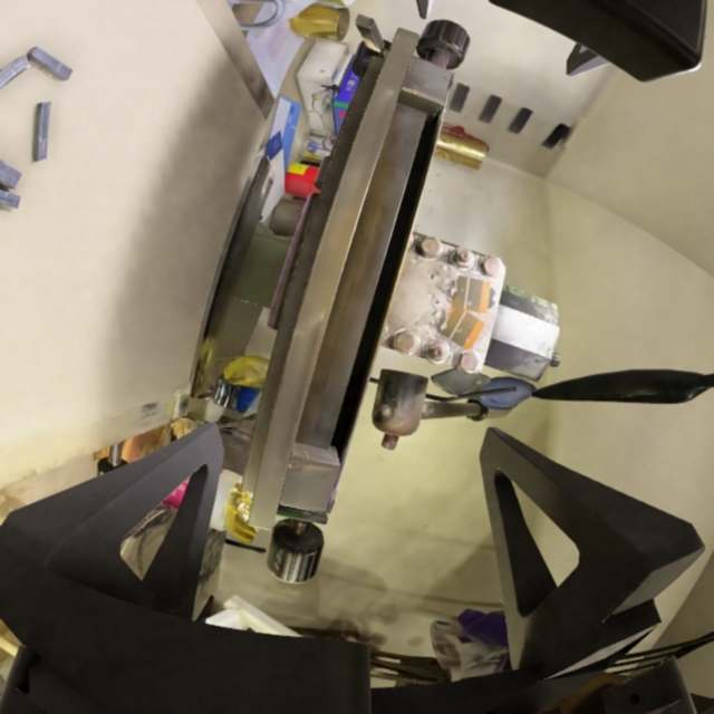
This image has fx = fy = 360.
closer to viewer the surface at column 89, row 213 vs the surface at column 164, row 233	The surface at column 89, row 213
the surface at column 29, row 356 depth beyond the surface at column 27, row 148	3.8 cm
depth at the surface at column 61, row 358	14.0 cm
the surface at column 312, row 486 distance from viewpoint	15.0 cm
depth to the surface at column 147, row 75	12.0 cm
